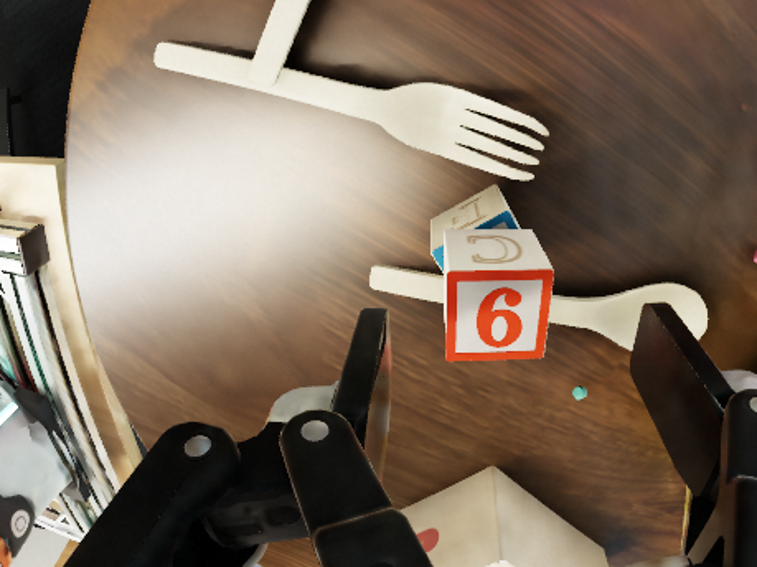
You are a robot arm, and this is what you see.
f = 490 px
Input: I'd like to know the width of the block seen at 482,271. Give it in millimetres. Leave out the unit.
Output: 30
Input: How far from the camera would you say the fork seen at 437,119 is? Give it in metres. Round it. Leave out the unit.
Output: 0.17
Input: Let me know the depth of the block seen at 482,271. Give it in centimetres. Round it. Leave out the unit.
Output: 13
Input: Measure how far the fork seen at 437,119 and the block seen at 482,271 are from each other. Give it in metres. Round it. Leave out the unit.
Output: 0.07
